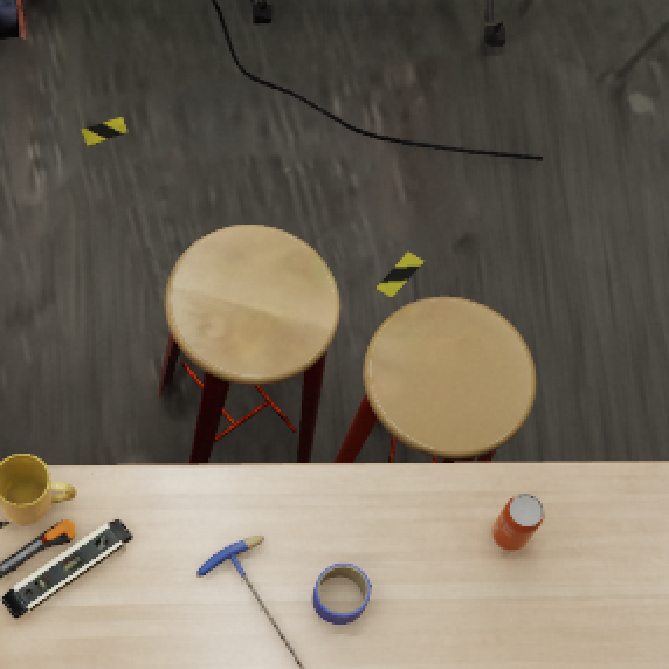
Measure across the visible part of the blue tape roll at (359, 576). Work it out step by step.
Actual span ≈ 9.9 cm
Opposite edges: (326, 622), (354, 566)
Span in pixels = √((354 − 326)² + (622 − 566)²) = 63 px
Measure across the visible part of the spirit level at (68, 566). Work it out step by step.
Actual span ≈ 22.6 cm
Opposite edges: (7, 609), (126, 527)
Span in pixels = √((126 − 7)² + (609 − 527)²) = 145 px
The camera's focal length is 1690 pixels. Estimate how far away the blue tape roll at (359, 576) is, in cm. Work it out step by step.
Distance = focal length × actual span / span in pixels = 1690 × 9.9 / 63 = 265.6 cm
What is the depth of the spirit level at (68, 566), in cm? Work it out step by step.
Distance = focal length × actual span / span in pixels = 1690 × 22.6 / 145 = 263.4 cm
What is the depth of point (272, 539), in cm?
273.9
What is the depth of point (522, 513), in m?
2.681
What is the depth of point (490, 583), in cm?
276.0
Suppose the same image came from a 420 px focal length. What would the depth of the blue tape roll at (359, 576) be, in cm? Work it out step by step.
Distance = focal length × actual span / span in pixels = 420 × 9.9 / 63 = 66.0 cm
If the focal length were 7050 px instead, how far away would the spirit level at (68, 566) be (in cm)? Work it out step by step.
Distance = focal length × actual span / span in pixels = 7050 × 22.6 / 145 = 1098.8 cm
